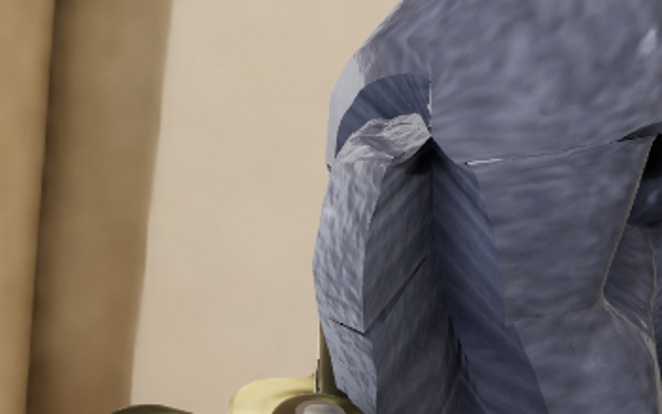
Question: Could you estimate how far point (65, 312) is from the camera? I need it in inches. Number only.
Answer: 10

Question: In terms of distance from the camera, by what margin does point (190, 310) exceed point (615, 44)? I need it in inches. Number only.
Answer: 6

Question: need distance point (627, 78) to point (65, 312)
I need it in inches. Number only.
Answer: 7

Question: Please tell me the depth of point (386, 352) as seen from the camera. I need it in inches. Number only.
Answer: 5

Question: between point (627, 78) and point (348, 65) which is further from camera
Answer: point (348, 65)

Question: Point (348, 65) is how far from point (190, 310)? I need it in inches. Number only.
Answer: 6

